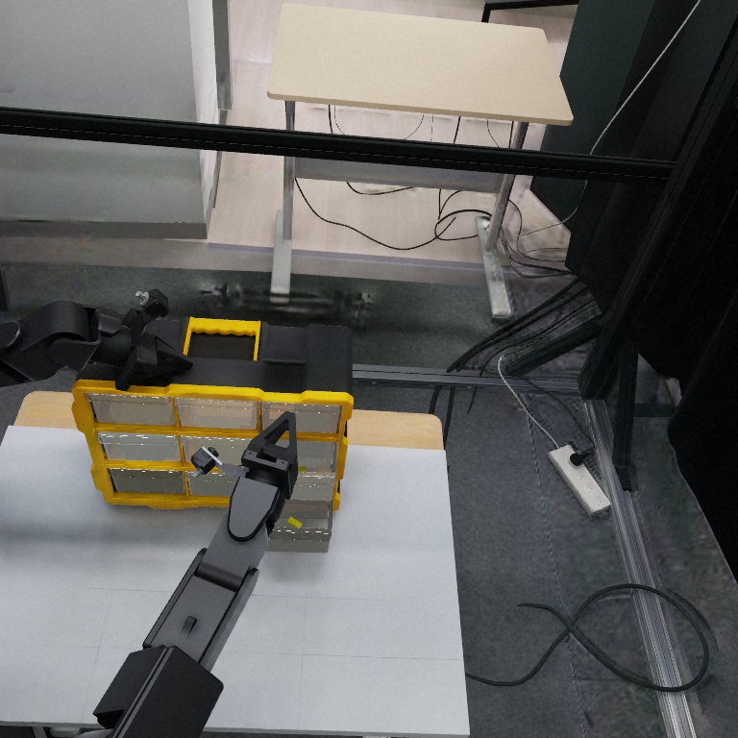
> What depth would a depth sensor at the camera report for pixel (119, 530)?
About 1.26m
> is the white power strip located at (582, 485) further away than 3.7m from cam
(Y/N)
N
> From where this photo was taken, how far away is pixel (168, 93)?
About 2.33m
